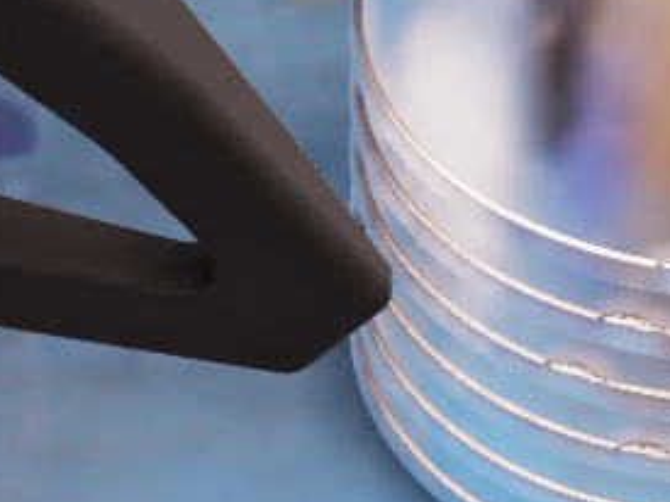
<question>How far away does the point at column 157, row 308 sit from the point where this was shot?</question>
<answer>Around 304 mm.</answer>
<question>What distance separates the point at column 593, row 154 from the camera?</question>
<answer>Roughly 314 mm from the viewpoint.</answer>
<question>What's the z-distance of the point at column 527, row 337 from the camera?</question>
<answer>Somewhere near 332 mm.</answer>
<question>What's the distance from my viewpoint to the point at column 354, row 378?</question>
<answer>About 369 mm from the camera.</answer>
